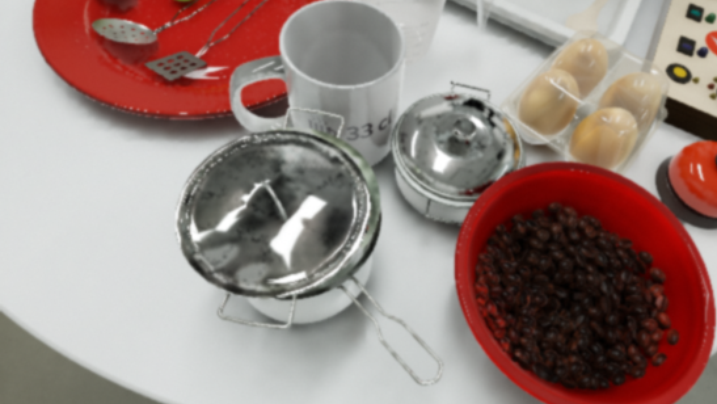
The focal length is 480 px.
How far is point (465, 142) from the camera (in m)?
0.34
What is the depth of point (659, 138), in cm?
43.1
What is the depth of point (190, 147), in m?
0.37
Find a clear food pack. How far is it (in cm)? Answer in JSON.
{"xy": [582, 109], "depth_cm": 34.4}
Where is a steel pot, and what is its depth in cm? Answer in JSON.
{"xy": [315, 306], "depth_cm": 28.3}
